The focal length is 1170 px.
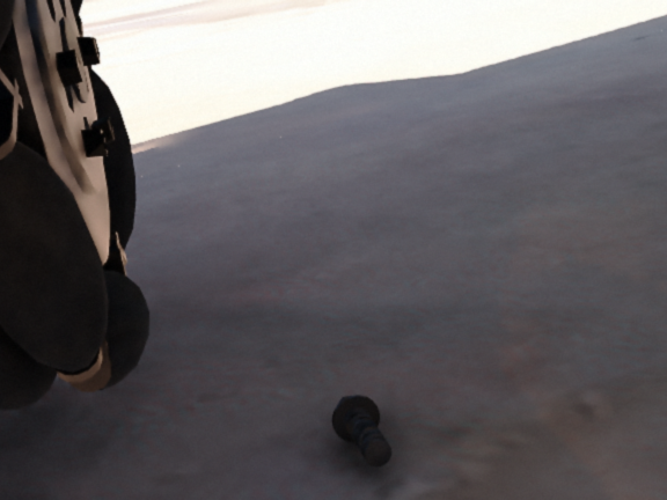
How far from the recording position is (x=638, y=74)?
0.607 metres

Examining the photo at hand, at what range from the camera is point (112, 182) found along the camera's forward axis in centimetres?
30.2

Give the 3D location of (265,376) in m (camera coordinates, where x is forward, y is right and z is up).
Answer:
(0.286, -0.017, -0.031)

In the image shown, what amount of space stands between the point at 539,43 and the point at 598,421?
70.8cm

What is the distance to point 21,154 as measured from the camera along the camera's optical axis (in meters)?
0.193

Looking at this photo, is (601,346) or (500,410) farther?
(601,346)

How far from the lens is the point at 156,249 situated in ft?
1.475

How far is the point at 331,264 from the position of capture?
375 mm

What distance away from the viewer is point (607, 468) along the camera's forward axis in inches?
8.14

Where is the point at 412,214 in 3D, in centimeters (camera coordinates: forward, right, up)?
(41.6, 2.8, 1.3)

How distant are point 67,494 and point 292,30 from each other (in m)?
1.390

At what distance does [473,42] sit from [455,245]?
2.215 feet

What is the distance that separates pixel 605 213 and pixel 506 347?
106 millimetres

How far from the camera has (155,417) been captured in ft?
0.902

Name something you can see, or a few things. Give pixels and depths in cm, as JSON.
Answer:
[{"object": "small dark fastener", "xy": [346, 425], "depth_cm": 23.2}]

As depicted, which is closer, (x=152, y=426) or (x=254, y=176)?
(x=152, y=426)

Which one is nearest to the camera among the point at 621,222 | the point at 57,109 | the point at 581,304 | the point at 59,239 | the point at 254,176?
the point at 59,239

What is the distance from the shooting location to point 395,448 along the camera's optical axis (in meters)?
0.232
